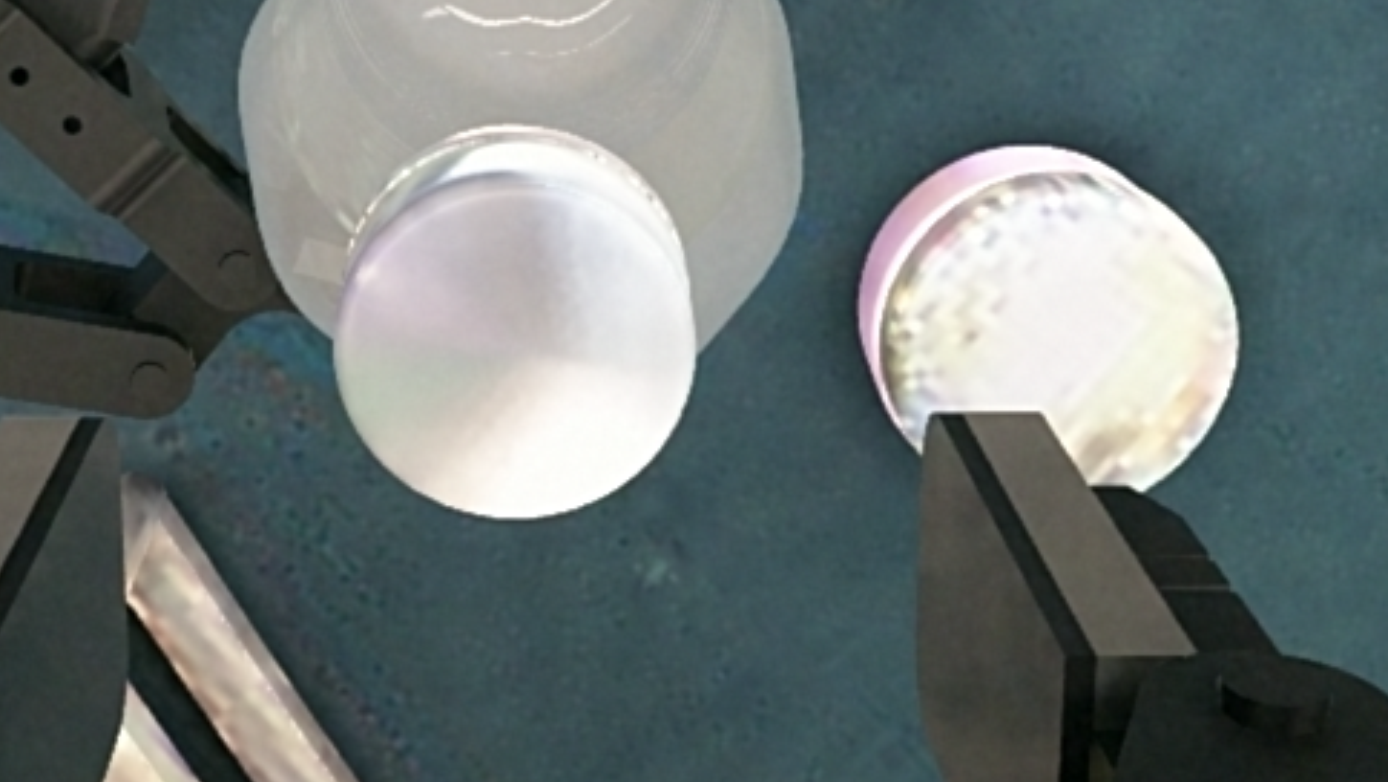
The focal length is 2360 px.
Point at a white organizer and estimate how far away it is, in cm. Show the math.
Position in the image: (182, 585)
Edges: (221, 737), (292, 689)
Apparent size = √((292 − 221)² + (737 − 689)²) = 86 px
Actual size ≈ 1.6 cm
Depth = focal length × actual size / apparent size = 2360 × 1.6 / 86 = 43.9 cm
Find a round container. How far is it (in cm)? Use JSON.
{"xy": [944, 188], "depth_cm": 41.6}
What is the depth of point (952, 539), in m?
0.144
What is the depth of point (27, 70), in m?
0.296
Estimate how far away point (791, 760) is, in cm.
45.5
